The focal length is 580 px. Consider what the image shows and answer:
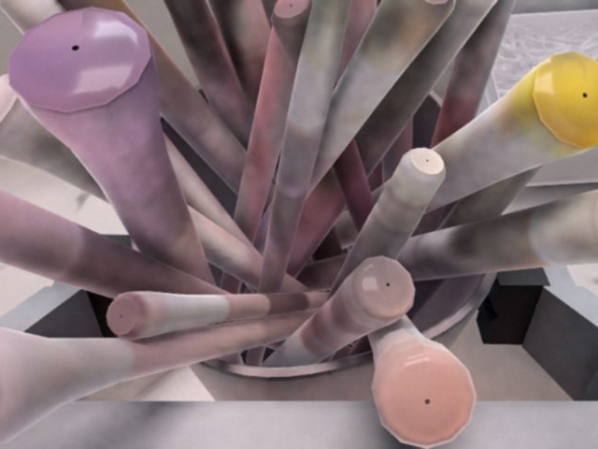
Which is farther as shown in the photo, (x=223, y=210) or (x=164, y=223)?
(x=223, y=210)

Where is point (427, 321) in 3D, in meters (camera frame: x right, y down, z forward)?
(0.037, 0.028, 0.164)

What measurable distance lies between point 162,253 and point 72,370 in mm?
34

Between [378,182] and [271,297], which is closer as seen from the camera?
[271,297]

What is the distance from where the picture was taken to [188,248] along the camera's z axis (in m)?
0.095

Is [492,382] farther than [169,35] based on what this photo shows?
No

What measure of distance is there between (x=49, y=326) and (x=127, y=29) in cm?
6.5

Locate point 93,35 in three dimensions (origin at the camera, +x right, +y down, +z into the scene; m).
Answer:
(-0.021, -0.020, 0.061)

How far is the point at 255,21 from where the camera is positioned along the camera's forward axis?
108 mm

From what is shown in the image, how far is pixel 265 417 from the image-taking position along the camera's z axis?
3.08 inches

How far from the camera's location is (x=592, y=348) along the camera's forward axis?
0.101m

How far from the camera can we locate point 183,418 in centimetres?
7.8

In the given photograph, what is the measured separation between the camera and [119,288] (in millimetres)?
83

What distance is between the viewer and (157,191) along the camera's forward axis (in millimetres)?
78

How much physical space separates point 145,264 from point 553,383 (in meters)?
0.199

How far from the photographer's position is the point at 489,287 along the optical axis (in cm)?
9.9

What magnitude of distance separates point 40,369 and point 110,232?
334 millimetres
